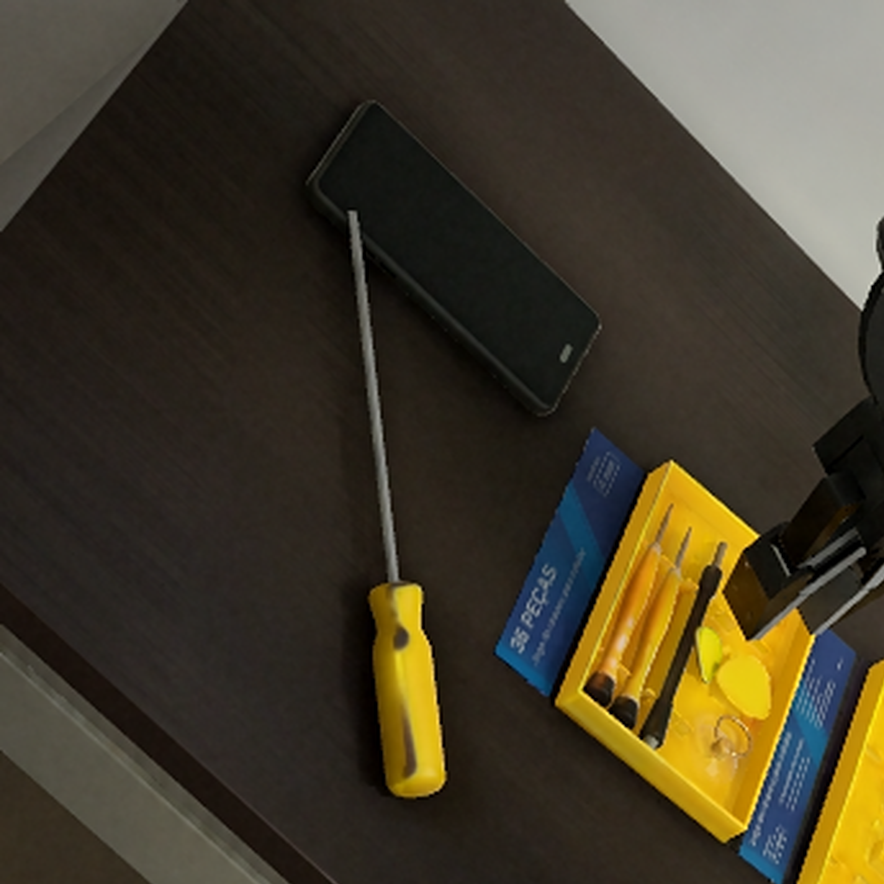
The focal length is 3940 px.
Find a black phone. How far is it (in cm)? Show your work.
Location: (402, 188)
Opposite edges: (334, 142), (575, 374)
Size in pixels = √((575 − 334)² + (374 − 142)²) = 335 px
Actual size ≈ 15.0 cm
Depth = focal length × actual size ÷ size in pixels = 3940 × 15.0 ÷ 335 = 176.4 cm
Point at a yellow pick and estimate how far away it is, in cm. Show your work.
Location: (733, 677)
Opposite edges: (724, 661), (770, 707)
Size in pixels = √((770 − 724)² + (707 − 661)²) = 65 px
Actual size ≈ 3.0 cm
Depth = focal length × actual size ÷ size in pixels = 3940 × 3.0 ÷ 65 = 181.8 cm
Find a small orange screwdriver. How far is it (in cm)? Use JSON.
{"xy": [638, 587], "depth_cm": 173.4}
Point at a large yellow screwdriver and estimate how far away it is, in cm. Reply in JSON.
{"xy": [417, 692], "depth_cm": 160.5}
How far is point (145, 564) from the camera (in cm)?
156.7
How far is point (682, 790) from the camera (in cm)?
170.5
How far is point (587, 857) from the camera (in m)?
1.666
